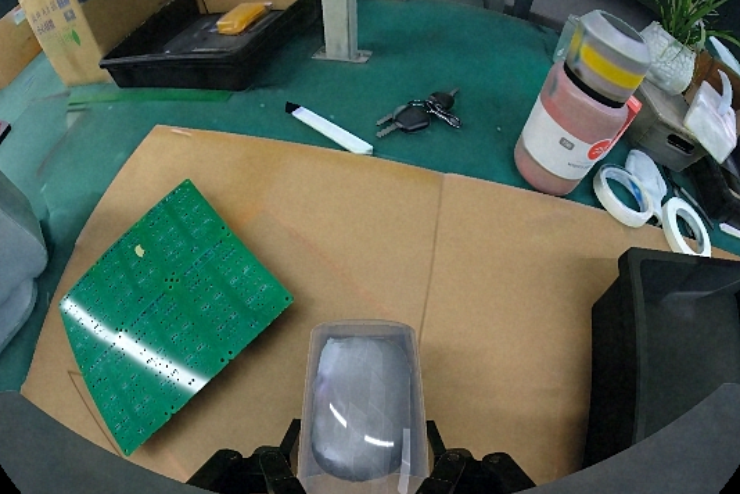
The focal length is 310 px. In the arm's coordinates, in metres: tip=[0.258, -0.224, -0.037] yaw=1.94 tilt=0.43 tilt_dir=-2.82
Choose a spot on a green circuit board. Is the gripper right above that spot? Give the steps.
Green circuit board: at (205, 310)
Going straight down, the gripper lands at: (363, 427)
Gap right in the image ≈ -0.123 m
Gap up in the image ≈ 0.075 m
Image right, in the arm's axes = (cos(yaw), sin(yaw)) = (cos(1.94), sin(1.94)) = (-0.361, 0.933)
Image up, in the arm's axes = (-sin(yaw), cos(yaw)) = (-0.933, -0.361)
Move = gap right × image right + gap up × image up = -0.123 × (-0.361, 0.933) + 0.075 × (-0.933, -0.361) = (-0.026, -0.142) m
Target = tip + move = (0.258, -0.224) + (-0.026, -0.142) = (0.232, -0.366) m
Distance to move = √((-0.026)² + (-0.142)²) = 0.144 m
Lined up (within 0.02 m)? 0.144 ≥ 0.02, so no
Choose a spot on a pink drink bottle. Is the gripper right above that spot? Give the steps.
Pink drink bottle: at (563, 149)
Going straight down, the gripper lands at: (363, 427)
Gap right in the image ≈ 0.191 m
Gap up in the image ≈ 0.213 m
Image right, in the arm's axes = (cos(yaw), sin(yaw)) = (cos(1.94), sin(1.94)) = (-0.361, 0.933)
Image up, in the arm's axes = (-sin(yaw), cos(yaw)) = (-0.933, -0.361)
Move = gap right × image right + gap up × image up = 0.191 × (-0.361, 0.933) + 0.213 × (-0.933, -0.361) = (-0.268, 0.101) m
Target = tip + move = (0.258, -0.224) + (-0.268, 0.101) = (-0.010, -0.123) m
Distance to move = √((-0.268)² + 0.101²) = 0.286 m
Lined up (within 0.02 m)? 0.286 ≥ 0.02, so no
